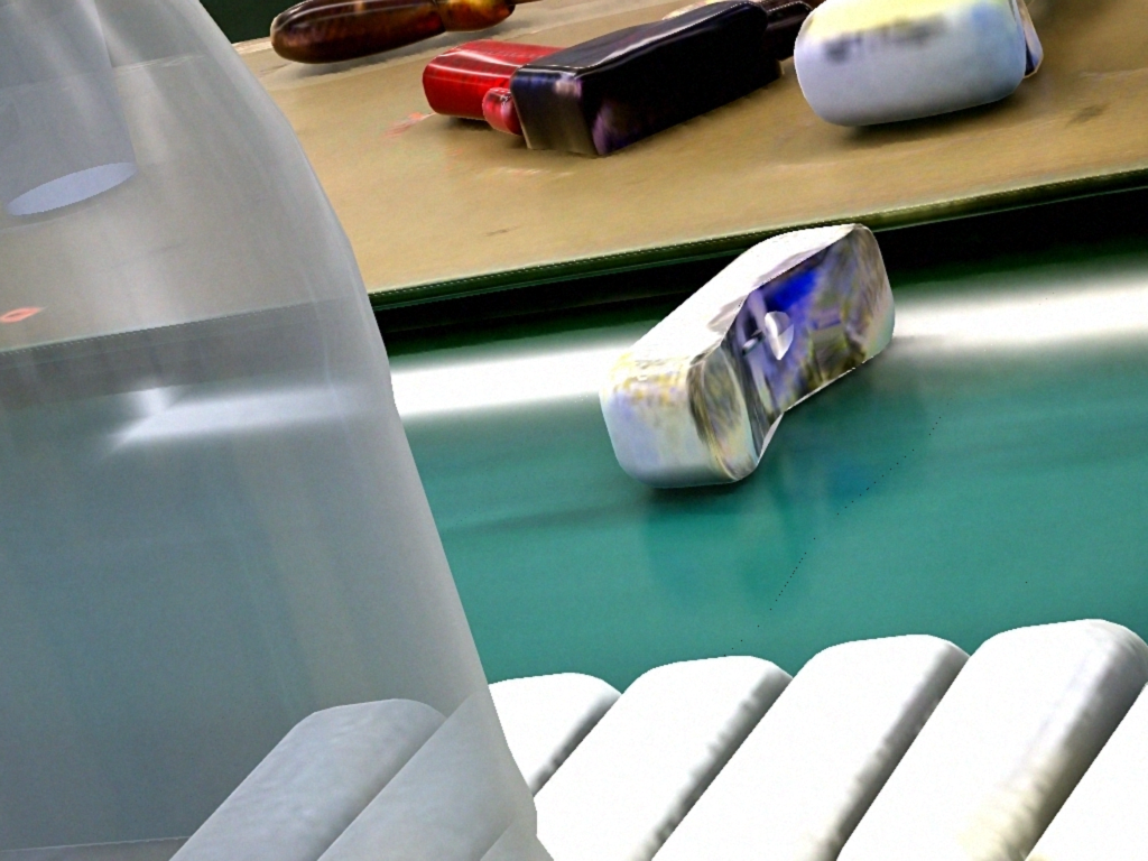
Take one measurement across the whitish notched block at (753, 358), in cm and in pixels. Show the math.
Physical span ≈ 3.2 cm
Opposite edges: (697, 291), (793, 405)
Apparent span = √((793 − 697)² + (405 − 291)²) = 149 px
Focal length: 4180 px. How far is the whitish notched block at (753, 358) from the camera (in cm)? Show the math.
Depth = focal length × physical span / apparent span = 4180 × 3.2 / 149 = 89.8 cm
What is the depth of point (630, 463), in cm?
86.0
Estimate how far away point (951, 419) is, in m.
0.858
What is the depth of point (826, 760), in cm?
58.6
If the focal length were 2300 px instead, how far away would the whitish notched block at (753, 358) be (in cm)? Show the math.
Depth = focal length × physical span / apparent span = 2300 × 3.2 / 149 = 49.4 cm
